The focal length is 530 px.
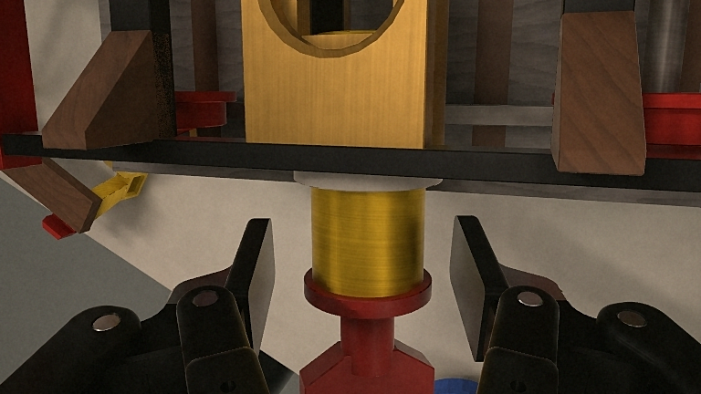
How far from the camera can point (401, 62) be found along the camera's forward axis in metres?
0.108

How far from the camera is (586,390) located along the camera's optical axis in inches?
4.19

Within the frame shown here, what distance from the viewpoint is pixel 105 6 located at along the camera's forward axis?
199mm

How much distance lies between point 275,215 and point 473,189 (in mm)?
172

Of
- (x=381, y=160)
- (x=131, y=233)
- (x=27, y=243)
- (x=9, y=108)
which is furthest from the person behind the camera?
(x=27, y=243)

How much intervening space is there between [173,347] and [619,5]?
106mm

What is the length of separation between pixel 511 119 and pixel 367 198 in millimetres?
54

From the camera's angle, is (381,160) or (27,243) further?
(27,243)

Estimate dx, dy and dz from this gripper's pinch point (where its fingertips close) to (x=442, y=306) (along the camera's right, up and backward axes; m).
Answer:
(0.048, -0.049, -0.136)

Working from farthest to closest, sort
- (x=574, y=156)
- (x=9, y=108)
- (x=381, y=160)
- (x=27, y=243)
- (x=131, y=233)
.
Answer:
1. (x=27, y=243)
2. (x=131, y=233)
3. (x=9, y=108)
4. (x=381, y=160)
5. (x=574, y=156)

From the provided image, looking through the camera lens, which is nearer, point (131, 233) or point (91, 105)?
point (91, 105)

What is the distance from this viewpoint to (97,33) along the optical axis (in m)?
0.333

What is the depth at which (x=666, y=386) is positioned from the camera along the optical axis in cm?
9.1

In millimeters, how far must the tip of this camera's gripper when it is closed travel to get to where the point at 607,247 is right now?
161

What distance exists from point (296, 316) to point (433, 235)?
0.334 feet

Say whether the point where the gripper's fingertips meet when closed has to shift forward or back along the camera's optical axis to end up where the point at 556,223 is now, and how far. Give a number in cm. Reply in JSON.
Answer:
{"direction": "forward", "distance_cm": 10.9}

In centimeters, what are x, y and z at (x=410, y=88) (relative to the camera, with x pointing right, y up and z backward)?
(1.2, 2.2, -10.8)

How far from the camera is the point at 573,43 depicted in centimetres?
9.3

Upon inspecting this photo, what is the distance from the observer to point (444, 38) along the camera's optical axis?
0.427 feet

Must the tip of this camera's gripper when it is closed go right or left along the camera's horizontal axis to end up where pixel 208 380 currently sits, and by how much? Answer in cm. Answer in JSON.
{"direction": "left", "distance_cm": 2.6}

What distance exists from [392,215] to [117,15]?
0.084m

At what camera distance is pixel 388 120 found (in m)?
0.111

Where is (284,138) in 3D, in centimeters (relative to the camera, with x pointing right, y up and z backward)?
(-1.5, 1.3, -11.9)

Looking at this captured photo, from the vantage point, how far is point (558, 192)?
0.160 m

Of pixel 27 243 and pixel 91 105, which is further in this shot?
pixel 27 243

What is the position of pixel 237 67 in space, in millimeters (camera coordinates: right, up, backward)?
(-40, 46, -186)

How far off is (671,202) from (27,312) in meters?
1.688
